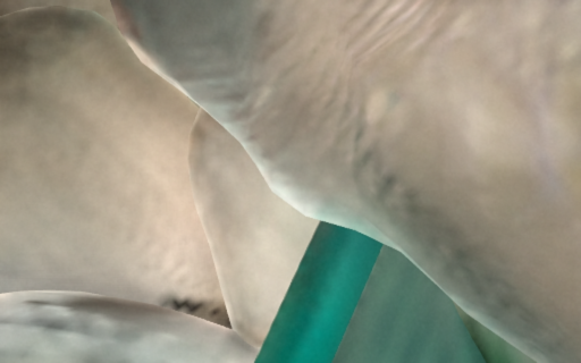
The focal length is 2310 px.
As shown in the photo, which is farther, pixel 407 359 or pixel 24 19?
pixel 24 19

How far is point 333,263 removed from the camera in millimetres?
525

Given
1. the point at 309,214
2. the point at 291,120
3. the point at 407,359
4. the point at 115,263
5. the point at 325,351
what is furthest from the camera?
the point at 115,263

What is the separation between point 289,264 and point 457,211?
0.194 m

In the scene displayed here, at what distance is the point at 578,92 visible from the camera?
0.343m

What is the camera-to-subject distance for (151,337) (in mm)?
601

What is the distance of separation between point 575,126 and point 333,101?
0.064 m

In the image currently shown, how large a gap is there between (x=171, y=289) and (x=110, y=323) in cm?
3.8

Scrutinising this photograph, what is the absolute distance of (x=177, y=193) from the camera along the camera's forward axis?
64.9 centimetres

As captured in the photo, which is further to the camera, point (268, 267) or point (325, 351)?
point (268, 267)

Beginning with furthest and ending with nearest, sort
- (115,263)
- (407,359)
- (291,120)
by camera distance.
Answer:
(115,263) > (407,359) > (291,120)

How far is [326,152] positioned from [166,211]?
0.761 feet

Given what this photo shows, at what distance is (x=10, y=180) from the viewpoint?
0.648 m

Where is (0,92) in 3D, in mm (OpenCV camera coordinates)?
(-82, -25, 651)

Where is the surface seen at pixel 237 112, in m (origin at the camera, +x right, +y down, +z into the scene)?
(-0.010, -0.013, 0.444)

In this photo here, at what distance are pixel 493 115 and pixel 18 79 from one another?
31.2 cm

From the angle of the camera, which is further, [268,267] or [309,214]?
[268,267]

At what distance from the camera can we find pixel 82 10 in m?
0.682

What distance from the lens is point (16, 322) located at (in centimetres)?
61.5

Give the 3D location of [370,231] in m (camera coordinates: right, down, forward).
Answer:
(0.015, 0.010, 0.446)

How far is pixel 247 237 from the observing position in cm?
59.5

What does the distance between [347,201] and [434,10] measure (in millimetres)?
83

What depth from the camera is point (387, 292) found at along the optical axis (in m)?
0.562
